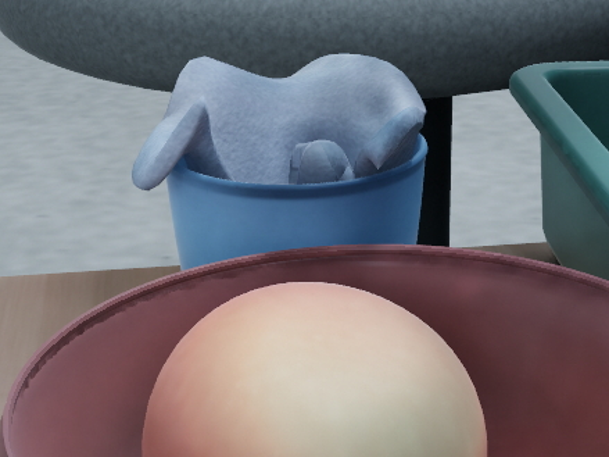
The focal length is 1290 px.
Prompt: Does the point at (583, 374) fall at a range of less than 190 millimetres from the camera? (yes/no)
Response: no

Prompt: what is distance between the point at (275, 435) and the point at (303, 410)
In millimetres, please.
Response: 7 millimetres

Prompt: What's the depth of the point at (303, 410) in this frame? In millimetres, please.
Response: 245 millimetres

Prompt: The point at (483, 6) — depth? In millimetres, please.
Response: 625 millimetres

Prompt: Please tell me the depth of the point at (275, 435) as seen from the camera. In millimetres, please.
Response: 244 millimetres

